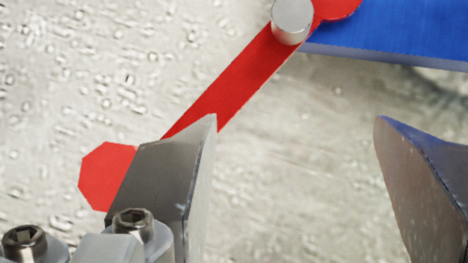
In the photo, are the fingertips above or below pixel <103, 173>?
above
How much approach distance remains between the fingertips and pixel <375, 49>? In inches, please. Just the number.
3.9
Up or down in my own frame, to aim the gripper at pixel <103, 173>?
down
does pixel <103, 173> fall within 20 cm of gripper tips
yes
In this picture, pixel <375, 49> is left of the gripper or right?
right
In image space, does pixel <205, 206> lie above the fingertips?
no
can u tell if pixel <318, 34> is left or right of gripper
right
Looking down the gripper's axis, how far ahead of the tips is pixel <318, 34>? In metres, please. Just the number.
0.103
